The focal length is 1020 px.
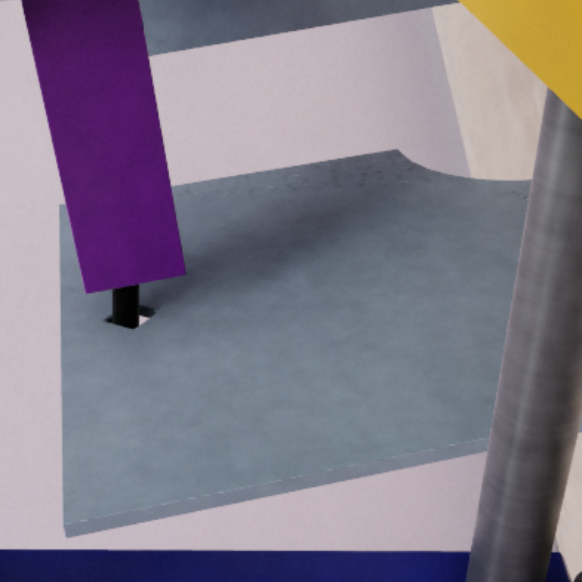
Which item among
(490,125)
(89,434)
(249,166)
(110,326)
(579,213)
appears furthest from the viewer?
(249,166)

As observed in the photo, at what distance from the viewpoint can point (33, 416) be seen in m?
0.52

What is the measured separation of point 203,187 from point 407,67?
0.989 feet

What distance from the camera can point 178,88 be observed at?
550 mm

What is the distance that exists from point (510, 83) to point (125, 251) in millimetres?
271

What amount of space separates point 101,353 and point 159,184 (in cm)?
3.8

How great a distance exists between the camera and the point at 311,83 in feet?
1.83

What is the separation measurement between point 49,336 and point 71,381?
332 mm

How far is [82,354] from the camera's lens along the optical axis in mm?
216

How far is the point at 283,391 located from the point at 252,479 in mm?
26

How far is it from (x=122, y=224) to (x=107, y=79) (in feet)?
0.10

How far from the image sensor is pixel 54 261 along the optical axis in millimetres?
533

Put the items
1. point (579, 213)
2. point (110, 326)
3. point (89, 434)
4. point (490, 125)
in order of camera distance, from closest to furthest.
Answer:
point (579, 213)
point (89, 434)
point (110, 326)
point (490, 125)

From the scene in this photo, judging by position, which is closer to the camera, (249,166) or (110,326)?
(110,326)

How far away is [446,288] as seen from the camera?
8.95 inches

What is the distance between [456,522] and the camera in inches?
21.37

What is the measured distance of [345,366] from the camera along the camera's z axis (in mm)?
203

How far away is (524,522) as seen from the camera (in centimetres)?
6.3

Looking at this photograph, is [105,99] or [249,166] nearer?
[105,99]

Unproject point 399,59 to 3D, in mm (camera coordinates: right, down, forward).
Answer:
(60, -129, 565)

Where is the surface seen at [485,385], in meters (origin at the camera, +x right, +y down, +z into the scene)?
(0.036, 0.018, 0.193)

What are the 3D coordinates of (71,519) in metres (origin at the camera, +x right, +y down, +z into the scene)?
(-0.036, 0.038, 0.169)
